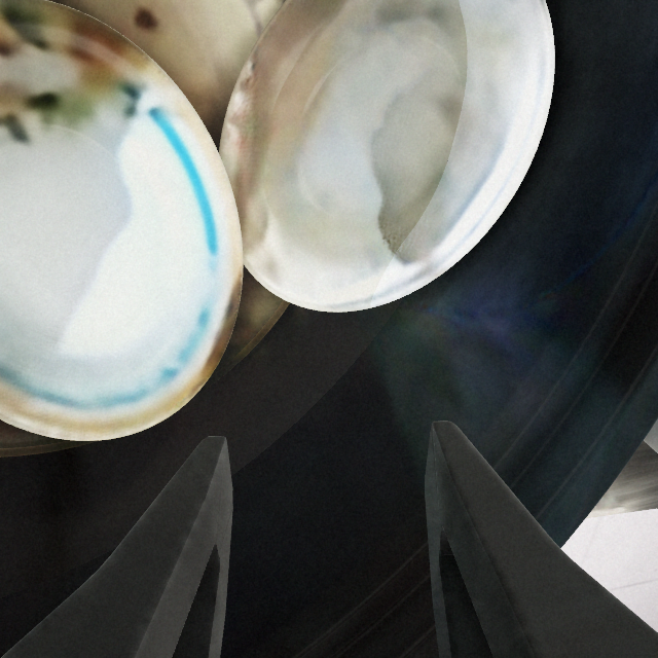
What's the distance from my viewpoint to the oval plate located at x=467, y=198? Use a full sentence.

The range from the camera to the oval plate located at x=467, y=198 is 25.1 centimetres.

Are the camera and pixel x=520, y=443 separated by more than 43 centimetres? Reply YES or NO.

NO.

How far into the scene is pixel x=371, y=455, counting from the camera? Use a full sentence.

The distance from the camera to pixel x=371, y=455 is 24.4 centimetres.

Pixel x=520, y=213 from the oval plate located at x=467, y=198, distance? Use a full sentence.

Measured in 3D, the distance from pixel x=520, y=213 to the oval plate located at x=467, y=198 is 1.9 centimetres.

